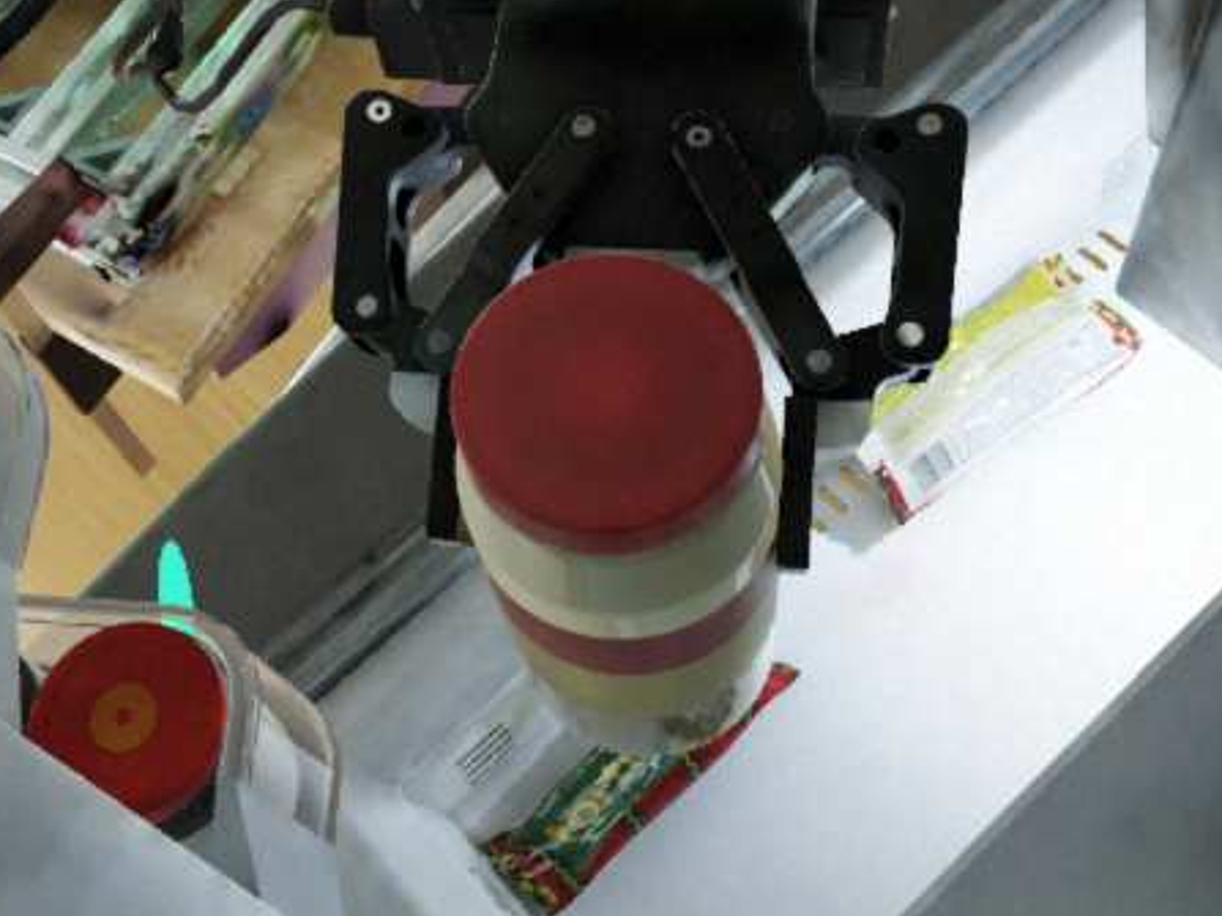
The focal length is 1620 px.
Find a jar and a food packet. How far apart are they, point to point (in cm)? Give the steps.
Jar: pixel (679, 641), depth ~ 35.4 cm
Food packet: pixel (1051, 329), depth ~ 83.8 cm
Offset across the image ~ 27.0 cm
Depth offset = 83.8 - 35.4 = 48.4 cm
Distance = sqrt(offset across the image**2 + depth offset**2) = sqrt(27.0**2 + 48.4**2) = 55.4 cm
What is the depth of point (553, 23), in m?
0.371
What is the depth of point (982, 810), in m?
0.764
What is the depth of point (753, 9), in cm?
35.6
